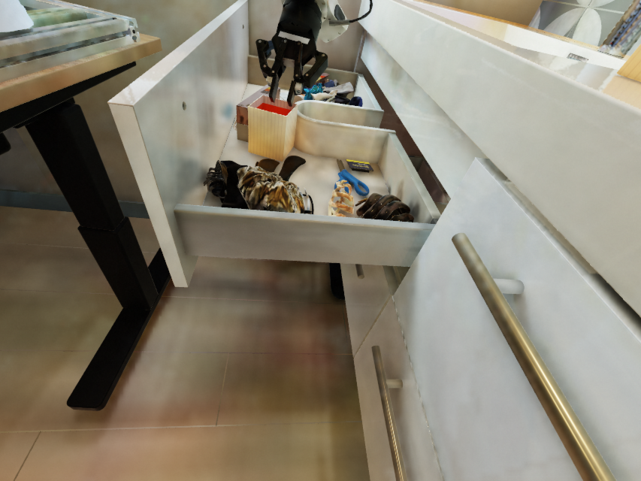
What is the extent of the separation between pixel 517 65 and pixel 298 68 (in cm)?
37.8

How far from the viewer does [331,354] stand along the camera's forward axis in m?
0.936

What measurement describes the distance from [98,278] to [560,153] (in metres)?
1.250

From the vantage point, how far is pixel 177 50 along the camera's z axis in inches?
12.98

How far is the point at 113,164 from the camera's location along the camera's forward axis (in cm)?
104.8

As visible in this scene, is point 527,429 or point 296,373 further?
point 296,373

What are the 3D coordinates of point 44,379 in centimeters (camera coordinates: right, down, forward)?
(-74.2, 37.4, 75.3)

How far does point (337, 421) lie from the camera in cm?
80.1

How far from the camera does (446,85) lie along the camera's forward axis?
318 millimetres

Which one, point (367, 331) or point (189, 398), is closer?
point (367, 331)

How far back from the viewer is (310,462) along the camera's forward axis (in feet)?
2.378

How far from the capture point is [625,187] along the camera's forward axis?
5.75 inches

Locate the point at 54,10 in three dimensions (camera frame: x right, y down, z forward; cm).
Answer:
(-47.3, -41.0, 49.8)

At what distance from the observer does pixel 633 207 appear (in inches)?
5.60

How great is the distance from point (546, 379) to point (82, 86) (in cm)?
72.8

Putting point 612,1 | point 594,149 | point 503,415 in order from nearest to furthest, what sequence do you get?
point 594,149 → point 503,415 → point 612,1

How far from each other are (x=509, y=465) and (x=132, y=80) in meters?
1.166
